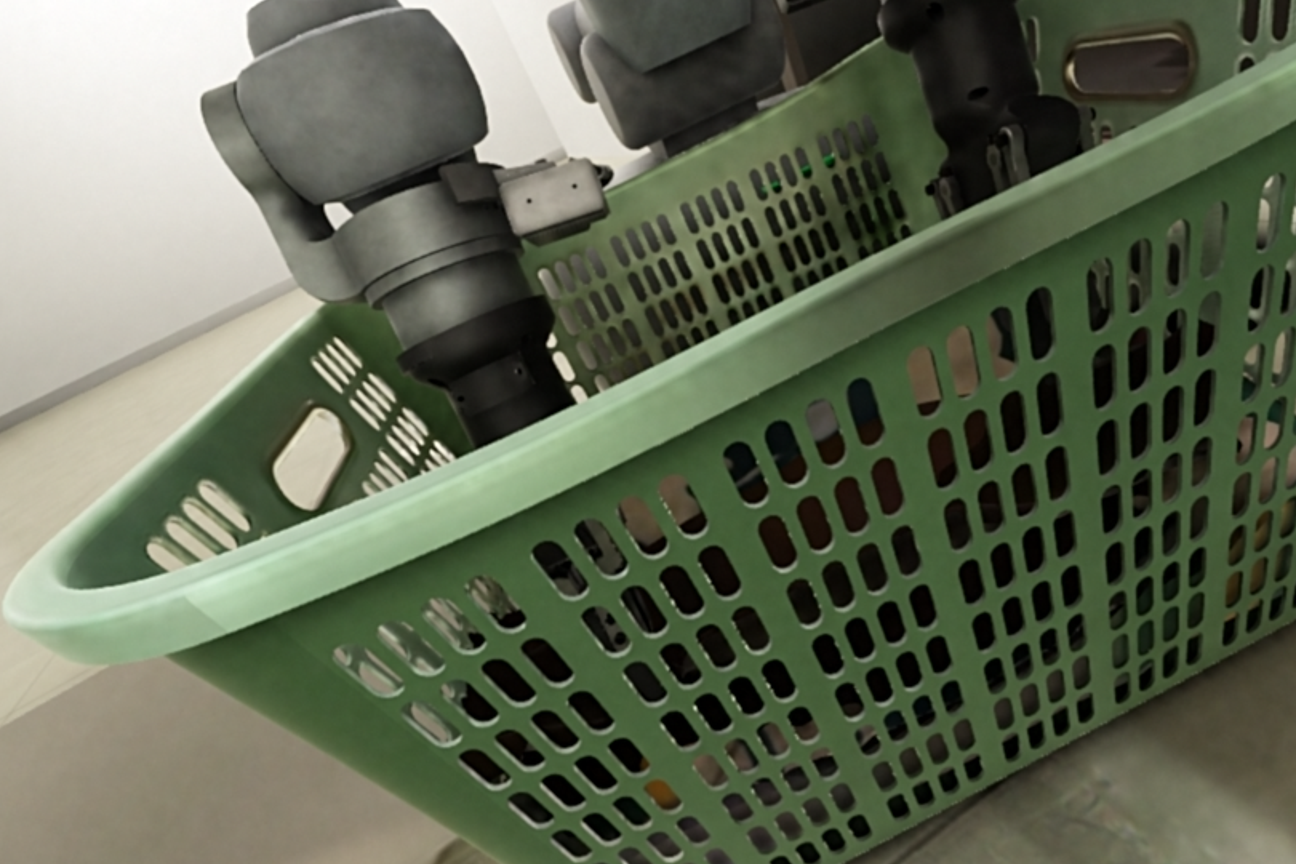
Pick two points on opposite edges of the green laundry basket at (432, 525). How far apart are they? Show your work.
True size ≈ 47.6 cm
Edges: (712, 137), (1014, 771)
Size in the image = sqrt((1014 - 712)^2 + (771 - 137)^2) = 702 px
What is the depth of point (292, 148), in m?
0.26
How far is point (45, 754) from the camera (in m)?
0.70
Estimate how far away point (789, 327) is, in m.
0.17
